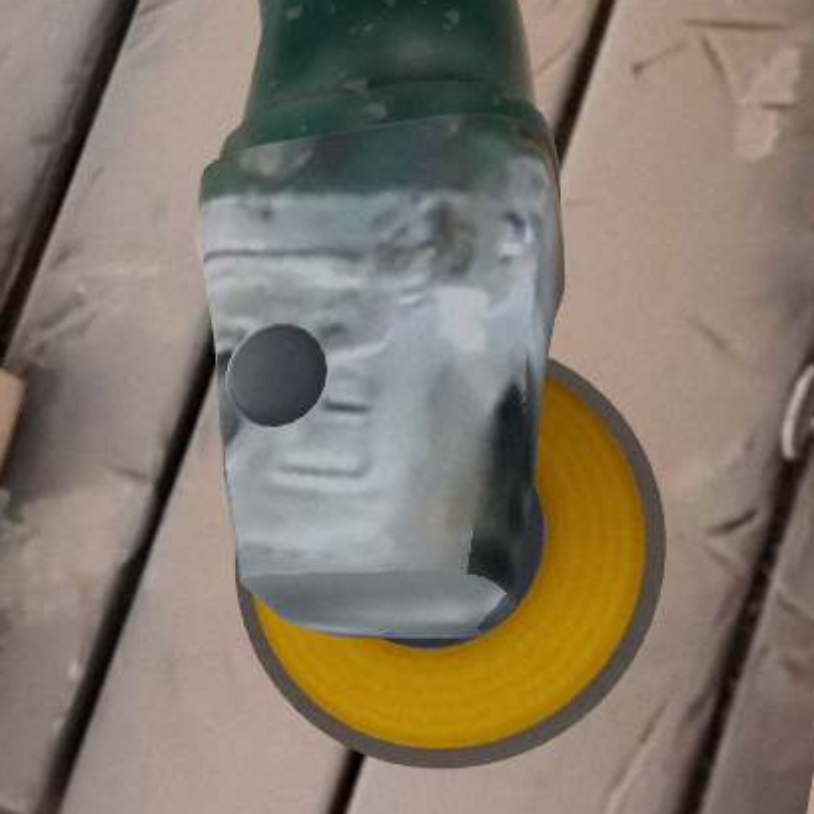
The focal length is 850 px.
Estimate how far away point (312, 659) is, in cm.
20.5
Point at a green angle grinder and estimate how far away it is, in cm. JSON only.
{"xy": [376, 491], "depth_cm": 13.9}
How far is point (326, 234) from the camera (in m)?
0.148
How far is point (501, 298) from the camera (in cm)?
14.3
